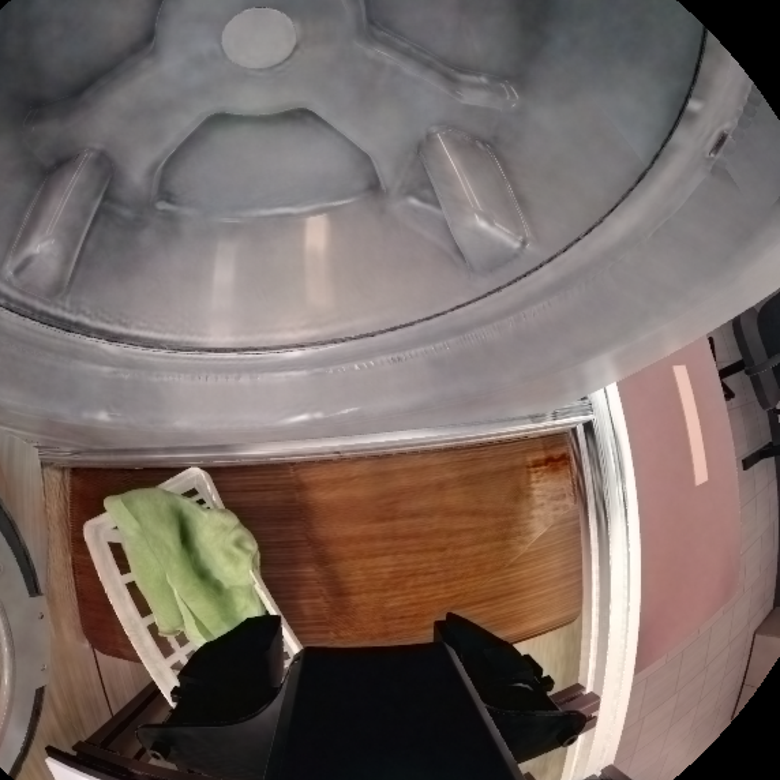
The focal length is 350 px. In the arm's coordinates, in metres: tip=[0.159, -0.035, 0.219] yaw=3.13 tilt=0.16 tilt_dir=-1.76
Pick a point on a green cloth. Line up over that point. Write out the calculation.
Green cloth: pixel (209, 548)
Where the gripper would land: (344, 566)
Gap right in the image ≈ -0.073 m
Gap up in the image ≈ 0.021 m
Image right, in the arm's axes = (cos(yaw), sin(yaw)) = (cos(3.13), sin(3.13)) = (-1.000, 0.012)
Image up, in the arm's axes = (-sin(yaw), cos(yaw)) = (-0.012, -1.000)
Move = gap right * image right + gap up * image up = -0.073 * (-1.000, 0.012) + 0.021 * (-0.012, -1.000) = (0.073, -0.022) m
Goal = tip + move = (0.159, -0.035) + (0.073, -0.022) = (0.232, -0.057) m
Length of the move = sqrt(0.073^2 + (-0.022)^2) = 0.076 m
Already lined up (within 0.02 m)? 0.076 >= 0.02, so no
